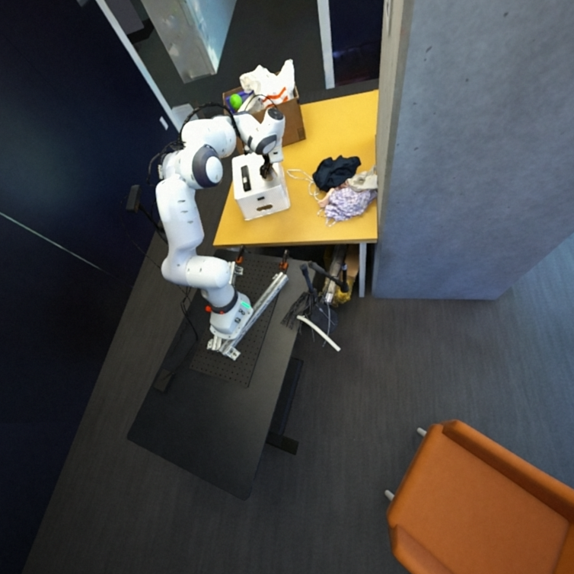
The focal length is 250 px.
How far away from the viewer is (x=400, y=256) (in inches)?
53.96

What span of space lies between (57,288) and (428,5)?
248.2cm

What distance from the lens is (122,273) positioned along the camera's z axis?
242.0 cm

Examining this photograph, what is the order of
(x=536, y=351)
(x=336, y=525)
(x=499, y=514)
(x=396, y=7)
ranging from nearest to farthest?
(x=396, y=7) → (x=499, y=514) → (x=336, y=525) → (x=536, y=351)

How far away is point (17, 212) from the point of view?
65.73 inches

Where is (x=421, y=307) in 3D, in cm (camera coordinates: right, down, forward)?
(93.1, 14.0, 176.7)

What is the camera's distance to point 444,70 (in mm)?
643

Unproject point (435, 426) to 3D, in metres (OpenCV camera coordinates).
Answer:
(0.646, 0.609, 1.109)

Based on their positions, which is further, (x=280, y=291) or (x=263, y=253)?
(x=263, y=253)

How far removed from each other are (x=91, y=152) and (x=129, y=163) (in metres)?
0.38

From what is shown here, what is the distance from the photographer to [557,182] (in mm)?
875

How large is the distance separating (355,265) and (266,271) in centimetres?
60.4

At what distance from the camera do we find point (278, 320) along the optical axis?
1177 mm

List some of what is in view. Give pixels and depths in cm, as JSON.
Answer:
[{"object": "dark cloth", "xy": [323, 176], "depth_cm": 139.6}, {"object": "cream cloth", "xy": [364, 179], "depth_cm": 128.5}, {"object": "patterned purple cloth", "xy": [346, 199], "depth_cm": 131.2}]

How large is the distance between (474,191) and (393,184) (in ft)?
0.96

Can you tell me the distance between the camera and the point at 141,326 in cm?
228.5

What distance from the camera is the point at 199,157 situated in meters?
0.71

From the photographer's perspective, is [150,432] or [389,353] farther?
[389,353]
